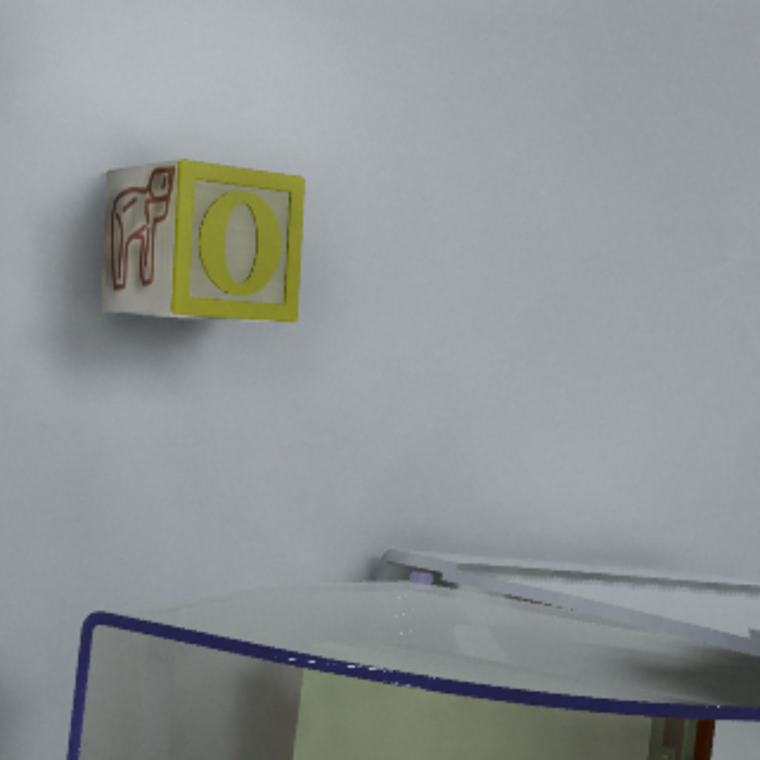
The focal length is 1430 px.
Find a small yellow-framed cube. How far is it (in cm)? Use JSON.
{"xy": [195, 228], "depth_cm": 27.1}
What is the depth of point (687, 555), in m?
0.41
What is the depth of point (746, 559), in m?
0.43
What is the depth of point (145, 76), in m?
0.29
